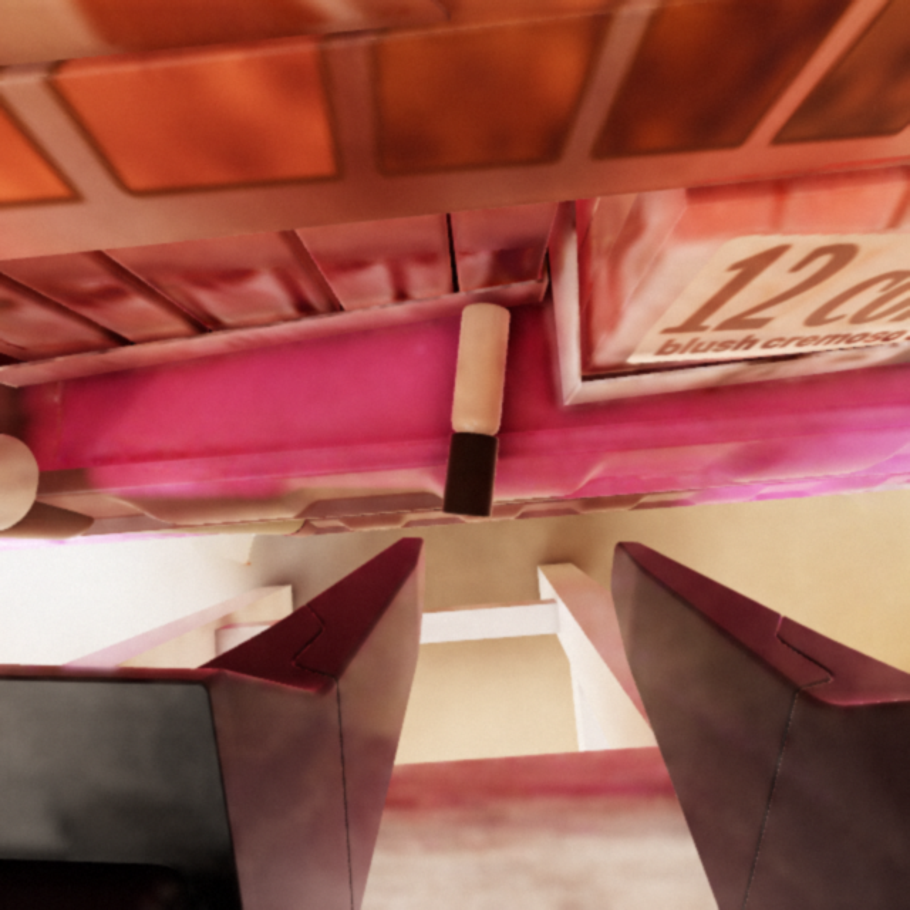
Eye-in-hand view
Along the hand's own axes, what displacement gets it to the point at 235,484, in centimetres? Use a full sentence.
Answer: Measured from the fingertips in gripper coordinates, the point at 235,484 lies 8.3 cm left, 1.2 cm down and 7.2 cm forward.
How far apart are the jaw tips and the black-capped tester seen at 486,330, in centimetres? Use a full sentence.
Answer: The black-capped tester seen at 486,330 is located 8.3 cm from the end effector's fingertips.
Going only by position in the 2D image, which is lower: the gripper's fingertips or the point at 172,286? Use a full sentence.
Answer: In the 2D image, the gripper's fingertips appear lower than the point at 172,286.
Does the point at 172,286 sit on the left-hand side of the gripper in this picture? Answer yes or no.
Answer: Yes
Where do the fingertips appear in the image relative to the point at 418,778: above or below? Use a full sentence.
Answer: The fingertips appear above the point at 418,778 in the image.
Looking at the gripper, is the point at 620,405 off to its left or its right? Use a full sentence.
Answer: To line up with the point at 620,405, the gripper must shift right.
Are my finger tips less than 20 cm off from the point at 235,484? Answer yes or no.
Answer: Yes
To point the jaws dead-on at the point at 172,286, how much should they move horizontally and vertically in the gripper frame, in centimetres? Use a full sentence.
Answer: The in-plane displacement from the gripper axis to the point at 172,286 amounts to 8.5 cm left and 4.9 cm up.
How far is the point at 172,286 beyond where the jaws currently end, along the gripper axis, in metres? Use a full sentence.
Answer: Counting only the direction the gripper points, the point at 172,286 is ahead of the jaw tips by 0.053 m.
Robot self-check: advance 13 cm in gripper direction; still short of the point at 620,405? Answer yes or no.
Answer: No
